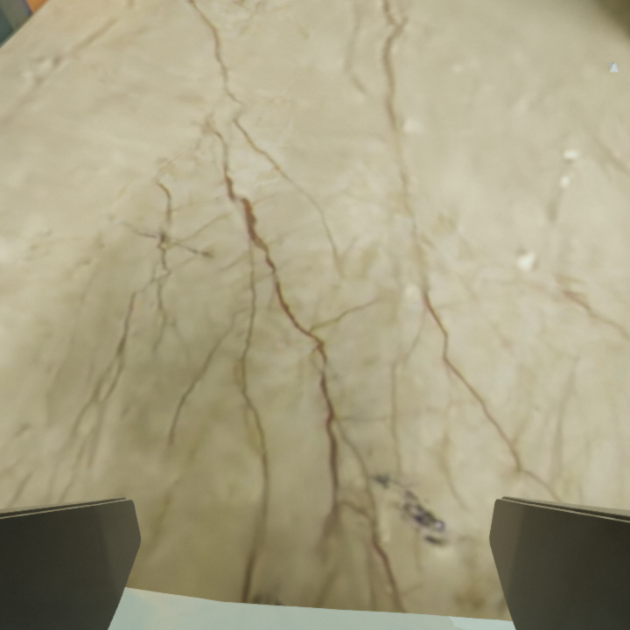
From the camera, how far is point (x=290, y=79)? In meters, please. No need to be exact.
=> ~0.34m
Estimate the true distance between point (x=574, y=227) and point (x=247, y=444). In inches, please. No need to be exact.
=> ~7in
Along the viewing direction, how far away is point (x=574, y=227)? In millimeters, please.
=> ~257mm
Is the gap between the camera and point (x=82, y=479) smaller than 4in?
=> No
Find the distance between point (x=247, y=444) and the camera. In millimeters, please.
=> ~230mm
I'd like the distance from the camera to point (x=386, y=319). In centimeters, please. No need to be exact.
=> ~25cm
